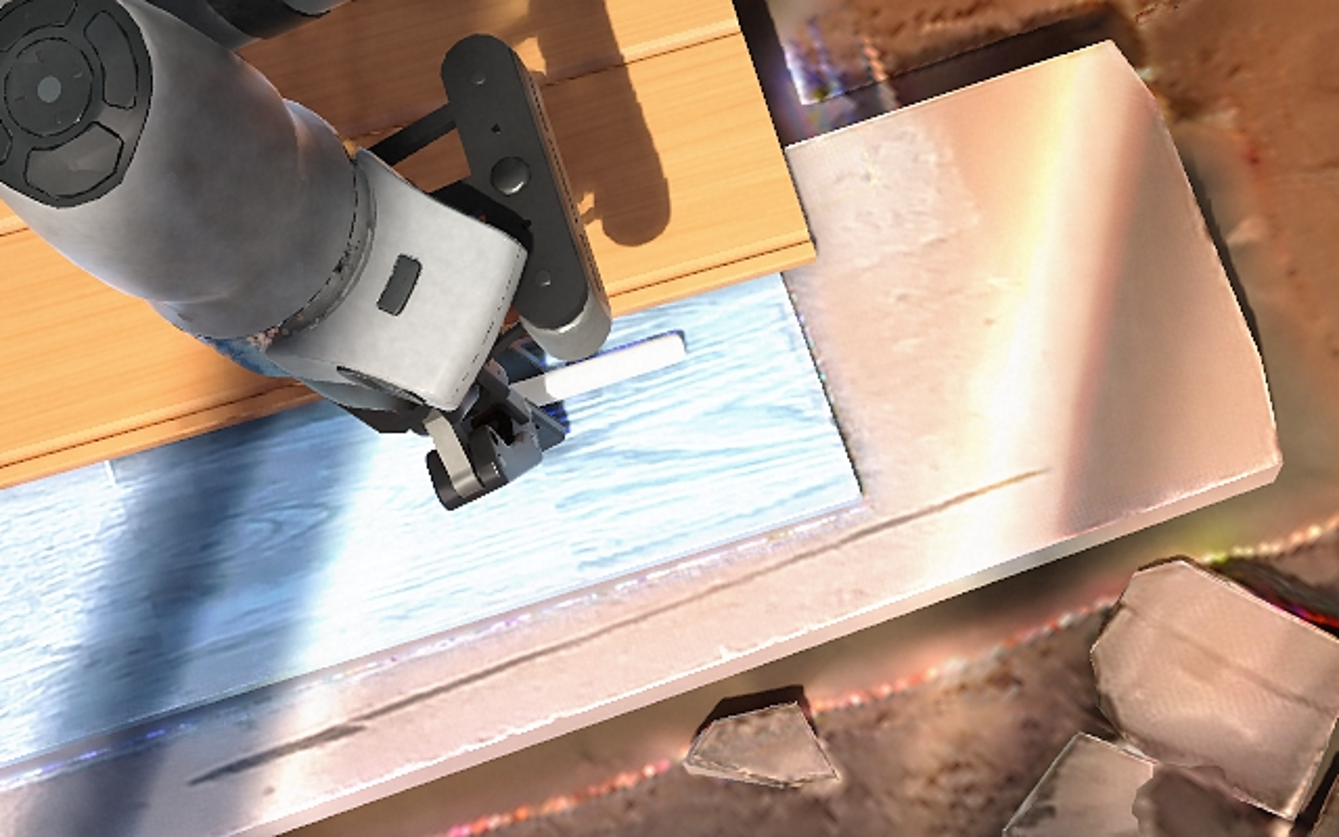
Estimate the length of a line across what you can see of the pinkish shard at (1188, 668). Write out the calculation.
Actual size ≈ 10.4 cm
Edges: (1100, 626), (1330, 736)
Size in the image = √((1330 - 1100)² + (736 - 626)²) = 255 px
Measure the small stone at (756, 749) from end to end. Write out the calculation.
Actual size ≈ 5.5 cm
Edges: (684, 761), (817, 740)
Size in the image = √((817 - 684)² + (761 - 740)²) = 135 px
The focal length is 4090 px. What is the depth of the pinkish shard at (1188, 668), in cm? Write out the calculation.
Distance = focal length × actual size / size in the image = 4090 × 10.4 / 255 = 166.8 cm
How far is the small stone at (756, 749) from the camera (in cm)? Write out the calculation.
Distance = focal length × actual size / size in the image = 4090 × 5.5 / 135 = 166.6 cm
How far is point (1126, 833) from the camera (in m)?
1.63
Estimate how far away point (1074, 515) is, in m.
1.62
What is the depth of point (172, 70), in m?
1.29
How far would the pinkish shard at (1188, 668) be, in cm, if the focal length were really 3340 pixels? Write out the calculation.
Distance = focal length × actual size / size in the image = 3340 × 10.4 / 255 = 136.2 cm
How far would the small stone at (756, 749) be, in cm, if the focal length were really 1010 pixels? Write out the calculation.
Distance = focal length × actual size / size in the image = 1010 × 5.5 / 135 = 41.1 cm
